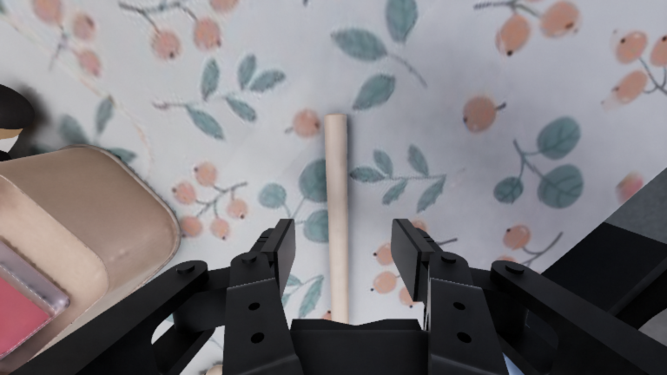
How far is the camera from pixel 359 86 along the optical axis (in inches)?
6.91

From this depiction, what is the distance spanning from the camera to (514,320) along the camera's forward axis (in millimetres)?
75

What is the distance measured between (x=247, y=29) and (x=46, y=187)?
15.7 cm

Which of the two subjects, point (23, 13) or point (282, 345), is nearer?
point (282, 345)

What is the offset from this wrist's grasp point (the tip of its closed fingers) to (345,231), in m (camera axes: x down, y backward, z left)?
(0.008, -0.063, -0.004)

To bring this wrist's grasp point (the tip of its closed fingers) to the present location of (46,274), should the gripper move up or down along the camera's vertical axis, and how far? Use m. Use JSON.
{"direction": "down", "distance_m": 0.030}

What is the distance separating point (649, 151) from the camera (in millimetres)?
186

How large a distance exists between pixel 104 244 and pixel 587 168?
13.66 inches

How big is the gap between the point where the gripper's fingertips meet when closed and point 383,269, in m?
0.105

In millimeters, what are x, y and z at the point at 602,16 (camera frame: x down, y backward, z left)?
(-116, -164, -183)

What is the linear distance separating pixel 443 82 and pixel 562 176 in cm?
12.3

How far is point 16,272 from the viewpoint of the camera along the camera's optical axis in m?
0.147

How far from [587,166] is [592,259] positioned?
5.36 inches

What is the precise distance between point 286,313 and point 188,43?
231 millimetres

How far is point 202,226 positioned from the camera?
7.97 inches

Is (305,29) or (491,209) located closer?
(305,29)

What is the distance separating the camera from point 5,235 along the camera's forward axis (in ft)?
0.495

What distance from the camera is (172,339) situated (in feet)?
0.245

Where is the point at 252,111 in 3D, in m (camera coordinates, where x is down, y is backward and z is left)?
(-0.057, -0.180, 0.060)

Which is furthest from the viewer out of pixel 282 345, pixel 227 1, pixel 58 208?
pixel 227 1

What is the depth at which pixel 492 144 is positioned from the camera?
7.30 inches

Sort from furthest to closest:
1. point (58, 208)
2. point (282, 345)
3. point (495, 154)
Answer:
point (495, 154) → point (58, 208) → point (282, 345)

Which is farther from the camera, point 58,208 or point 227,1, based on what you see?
point 227,1

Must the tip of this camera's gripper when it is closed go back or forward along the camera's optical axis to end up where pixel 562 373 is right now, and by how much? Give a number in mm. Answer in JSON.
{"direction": "back", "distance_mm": 67}

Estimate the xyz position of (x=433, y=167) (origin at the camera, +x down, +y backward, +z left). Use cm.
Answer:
(-1.6, -19.0, -7.9)

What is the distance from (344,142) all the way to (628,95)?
0.211m

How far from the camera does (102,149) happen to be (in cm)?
18.4
